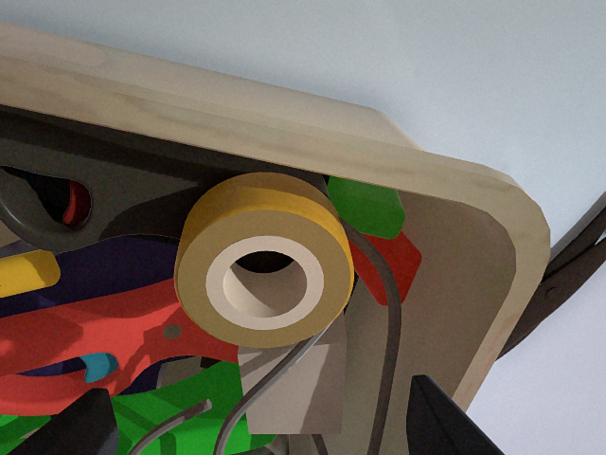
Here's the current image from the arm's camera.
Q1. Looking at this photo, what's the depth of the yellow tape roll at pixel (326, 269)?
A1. about 12.2 cm

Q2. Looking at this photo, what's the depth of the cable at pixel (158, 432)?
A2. about 16.0 cm

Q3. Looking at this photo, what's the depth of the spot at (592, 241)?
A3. about 20.4 cm

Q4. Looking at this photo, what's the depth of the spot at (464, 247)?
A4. about 12.8 cm

